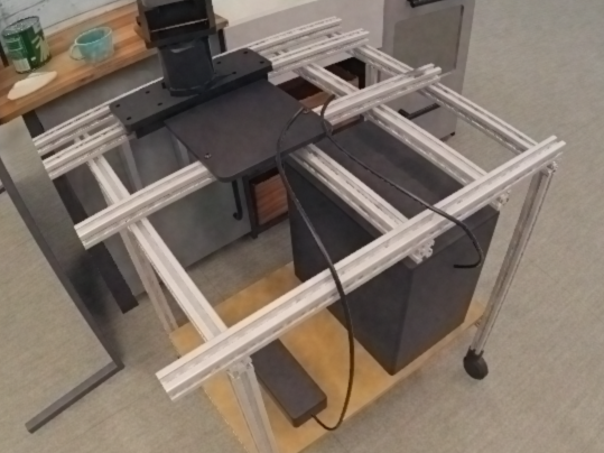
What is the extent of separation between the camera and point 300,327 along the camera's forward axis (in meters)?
0.791

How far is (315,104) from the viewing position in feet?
3.446

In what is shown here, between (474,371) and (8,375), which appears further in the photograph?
(8,375)

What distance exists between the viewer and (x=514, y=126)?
145.1cm

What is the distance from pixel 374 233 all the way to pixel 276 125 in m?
0.165

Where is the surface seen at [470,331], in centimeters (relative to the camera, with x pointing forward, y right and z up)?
(96.2, 33.3, -20.3)

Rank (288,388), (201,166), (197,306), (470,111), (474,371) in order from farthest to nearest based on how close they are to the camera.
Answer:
(474,371) > (288,388) > (470,111) > (201,166) > (197,306)

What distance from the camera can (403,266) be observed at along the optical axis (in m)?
0.550

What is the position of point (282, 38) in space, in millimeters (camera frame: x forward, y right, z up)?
(731, -29, 280)

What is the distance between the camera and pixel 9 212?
4.315ft

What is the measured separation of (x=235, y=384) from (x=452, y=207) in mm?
248

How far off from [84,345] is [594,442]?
1.030 meters

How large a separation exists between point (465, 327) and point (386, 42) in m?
0.610

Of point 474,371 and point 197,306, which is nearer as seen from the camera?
point 197,306

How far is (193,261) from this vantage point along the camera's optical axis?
3.564 feet

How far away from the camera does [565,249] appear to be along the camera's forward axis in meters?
1.100

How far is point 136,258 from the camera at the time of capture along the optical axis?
26.37 inches
